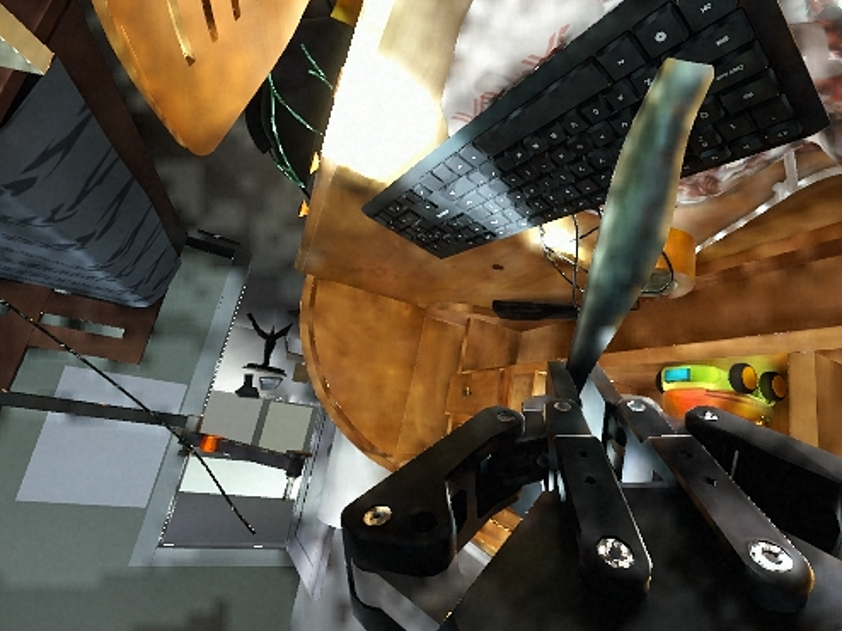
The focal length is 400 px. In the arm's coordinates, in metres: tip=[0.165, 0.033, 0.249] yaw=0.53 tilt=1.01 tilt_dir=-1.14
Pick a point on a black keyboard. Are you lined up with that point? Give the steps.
Black keyboard: at (559, 145)
Where the gripper would land, going straight down: (606, 21)
Offset right in the picture ≈ -0.009 m
Offset up in the picture ≈ -0.093 m
Picture right, in the arm's axes = (cos(yaw), sin(yaw)) = (cos(0.53), sin(0.53)) = (0.863, 0.506)
Picture up, in the arm's axes = (-sin(yaw), cos(yaw)) = (-0.506, 0.863)
Move = offset right * picture right + offset up * picture up = -0.009 * (0.863, 0.506) + (-0.093) * (-0.506, 0.863) = (0.039, -0.085) m
New position = tip + move = (0.165, 0.033) + (0.039, -0.085) = (0.204, -0.052) m
Distance to move = sqrt(0.039^2 + (-0.085)^2) = 0.094 m
Lined up (within 0.02 m)? 0.094 >= 0.02, so no
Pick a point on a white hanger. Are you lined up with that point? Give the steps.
White hanger: at (786, 190)
Where the gripper would land, going straight down: (606, 21)
Offset right in the picture ≈ 0.201 m
Offset up in the picture ≈ -0.155 m
Picture right, in the arm's axes = (cos(yaw), sin(yaw)) = (cos(0.53), sin(0.53)) = (0.863, 0.506)
Picture up, in the arm's axes = (-sin(yaw), cos(yaw)) = (-0.506, 0.863)
Move = offset right * picture right + offset up * picture up = 0.201 * (0.863, 0.506) + (-0.155) * (-0.506, 0.863) = (0.252, -0.032) m
New position = tip + move = (0.165, 0.033) + (0.252, -0.032) = (0.417, 0.001) m
Distance to move = sqrt(0.252^2 + (-0.032)^2) = 0.254 m
Lined up (within 0.02 m)? 0.254 >= 0.02, so no
